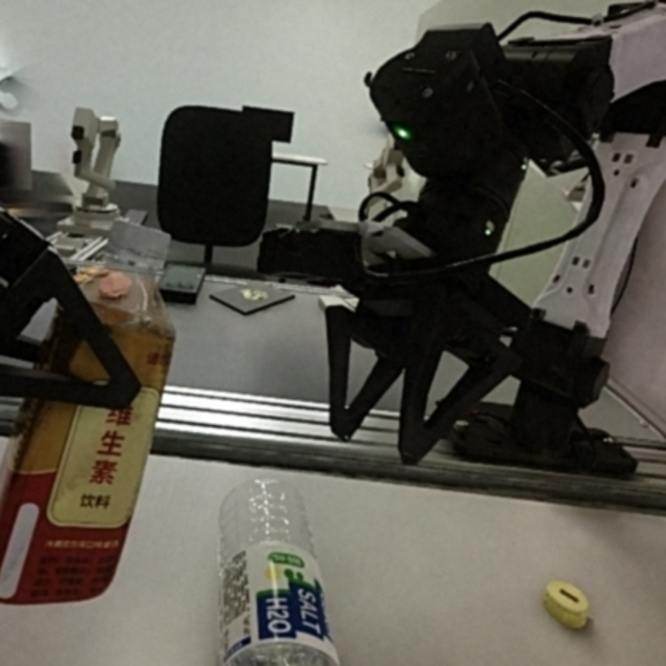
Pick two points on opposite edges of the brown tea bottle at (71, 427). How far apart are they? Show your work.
Real span ~ 6.7 cm
Opposite edges: (17, 412), (149, 450)
Apparent span = sqrt((149 - 17)**2 + (450 - 412)**2) = 137 px
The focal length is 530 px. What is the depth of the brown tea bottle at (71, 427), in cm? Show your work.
Distance = focal length * real span / apparent span = 530 * 6.7 / 137 = 25.9 cm
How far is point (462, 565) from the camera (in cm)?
44.0
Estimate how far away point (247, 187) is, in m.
2.19
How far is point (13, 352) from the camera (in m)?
0.28
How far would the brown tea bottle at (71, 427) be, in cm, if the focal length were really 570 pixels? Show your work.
Distance = focal length * real span / apparent span = 570 * 6.7 / 137 = 27.9 cm
